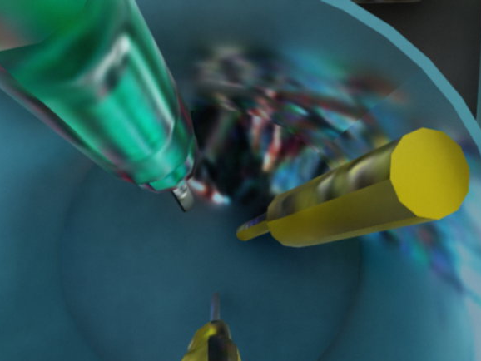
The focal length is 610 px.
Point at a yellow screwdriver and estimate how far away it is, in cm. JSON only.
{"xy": [419, 176], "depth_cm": 10.4}
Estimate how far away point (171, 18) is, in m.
0.120
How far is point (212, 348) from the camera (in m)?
0.117
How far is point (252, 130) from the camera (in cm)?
21.2
